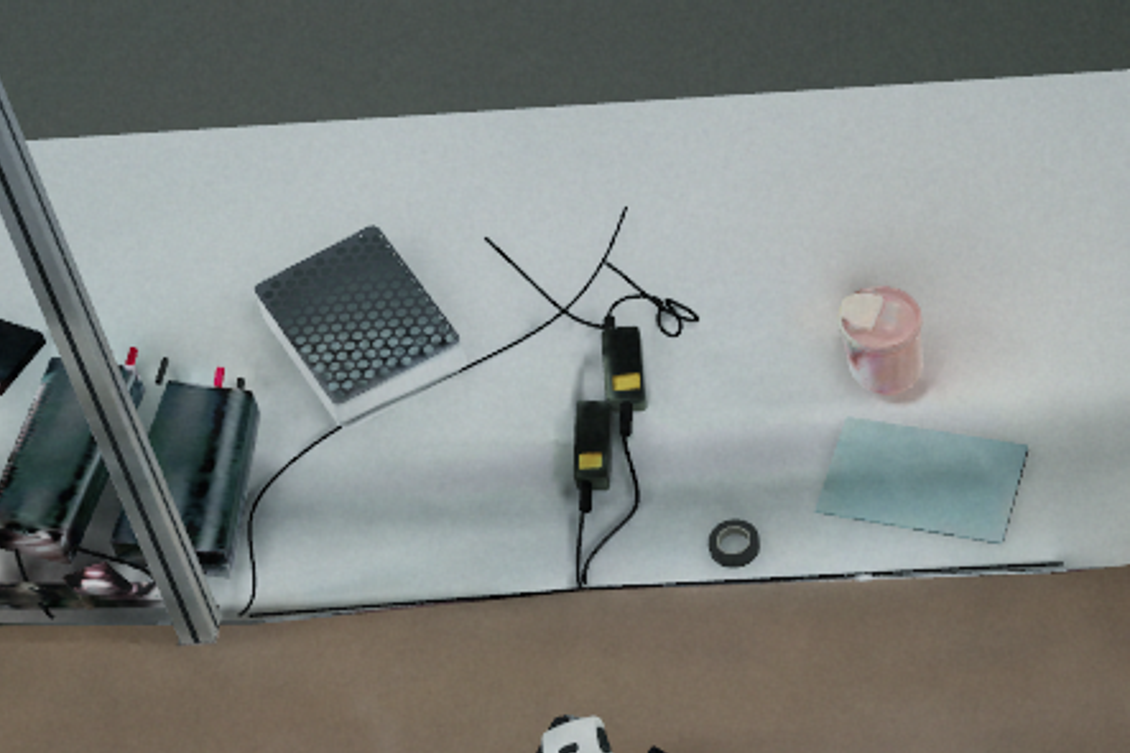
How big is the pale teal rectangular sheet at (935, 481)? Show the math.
Physical span ≈ 21.9 cm
Edge pixels: (831, 463), (1015, 495)
Apparent span = √((1015 - 831)² + (495 - 463)²) = 187 px
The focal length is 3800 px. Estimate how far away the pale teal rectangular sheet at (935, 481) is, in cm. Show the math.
Distance from the camera = focal length · physical span / apparent span = 3800 · 21.9 / 187 = 445.0 cm
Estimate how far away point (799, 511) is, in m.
4.461
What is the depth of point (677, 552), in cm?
446.3
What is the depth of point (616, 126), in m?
4.868
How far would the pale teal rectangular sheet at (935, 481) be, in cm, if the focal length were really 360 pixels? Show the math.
Distance from the camera = focal length · physical span / apparent span = 360 · 21.9 / 187 = 42.2 cm
